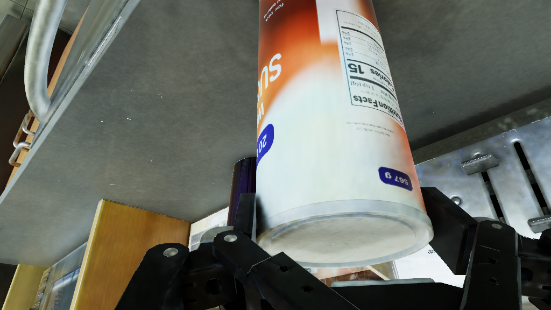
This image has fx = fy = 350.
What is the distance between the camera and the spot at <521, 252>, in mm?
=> Around 114 mm.
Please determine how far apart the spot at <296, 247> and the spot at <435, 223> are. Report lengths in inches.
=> Around 2.4 in.
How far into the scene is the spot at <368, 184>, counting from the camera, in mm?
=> Around 130 mm.
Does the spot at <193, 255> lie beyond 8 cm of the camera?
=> Yes.
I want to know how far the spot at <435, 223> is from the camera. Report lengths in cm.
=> Around 14.7 cm.
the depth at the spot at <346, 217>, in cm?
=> Around 12.9 cm.
